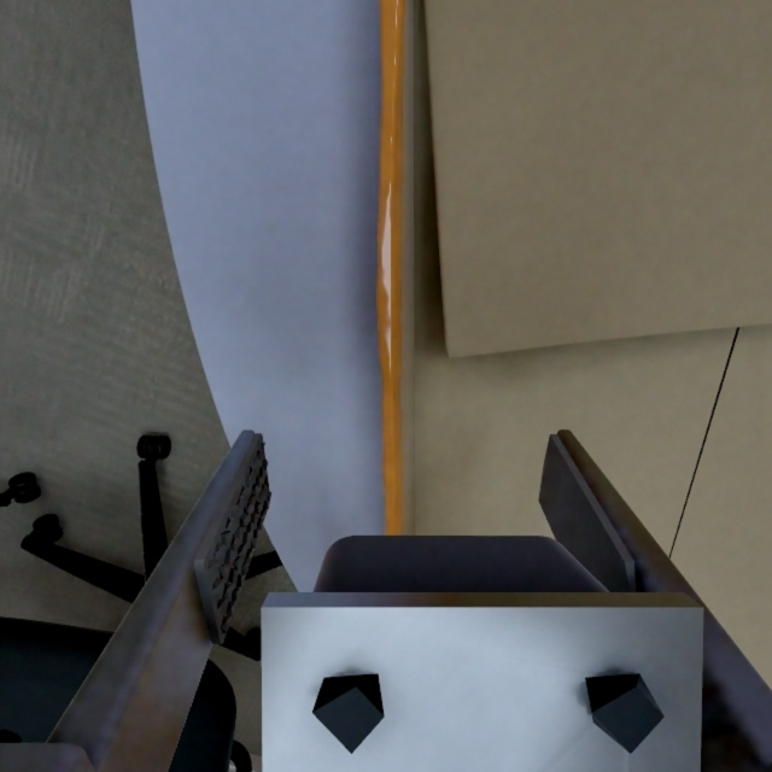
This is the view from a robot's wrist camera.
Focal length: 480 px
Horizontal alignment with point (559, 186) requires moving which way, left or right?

right

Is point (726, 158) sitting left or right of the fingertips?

right

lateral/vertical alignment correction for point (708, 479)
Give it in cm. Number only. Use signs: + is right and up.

+13.6, -4.4

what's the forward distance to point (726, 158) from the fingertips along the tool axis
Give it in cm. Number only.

4.6

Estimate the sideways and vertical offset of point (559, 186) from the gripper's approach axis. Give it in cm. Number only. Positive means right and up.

+4.8, +7.6

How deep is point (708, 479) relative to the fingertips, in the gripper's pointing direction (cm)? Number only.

5.3

